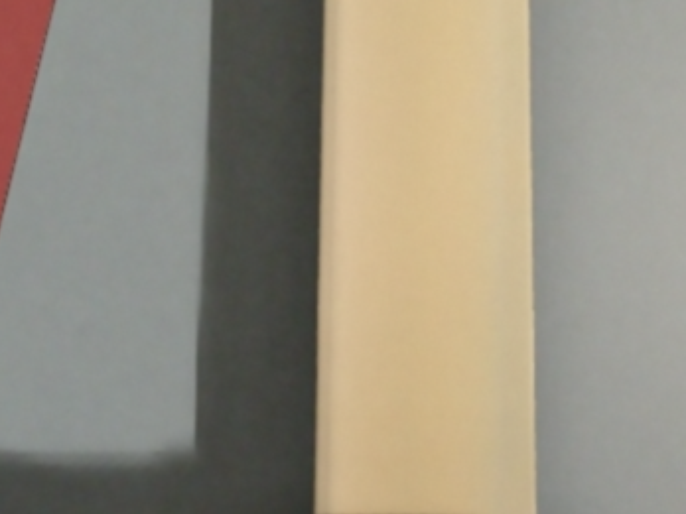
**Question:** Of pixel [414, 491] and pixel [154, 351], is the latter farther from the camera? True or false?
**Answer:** true

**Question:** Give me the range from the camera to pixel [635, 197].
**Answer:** 5.4 in

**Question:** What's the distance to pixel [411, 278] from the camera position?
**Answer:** 3.8 in

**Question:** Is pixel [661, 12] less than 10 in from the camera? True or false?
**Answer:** true

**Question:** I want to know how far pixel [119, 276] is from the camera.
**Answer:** 5.7 in

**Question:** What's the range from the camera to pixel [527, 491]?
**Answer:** 3.7 in

